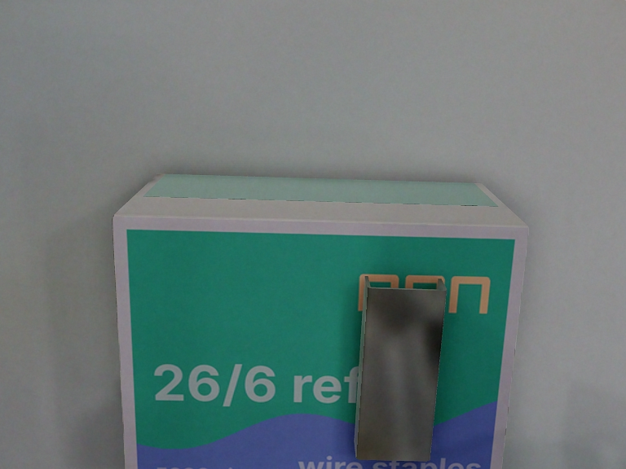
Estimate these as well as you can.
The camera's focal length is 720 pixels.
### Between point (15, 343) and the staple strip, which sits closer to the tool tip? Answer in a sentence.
I'd say the staple strip.

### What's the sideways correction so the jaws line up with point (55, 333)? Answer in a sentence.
It comes to 55 mm left.

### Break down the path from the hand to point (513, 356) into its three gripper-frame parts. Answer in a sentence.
It needs 33 mm right, 7 mm up and 20 mm forward.

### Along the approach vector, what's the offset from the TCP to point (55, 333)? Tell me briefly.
Something like 50 mm.

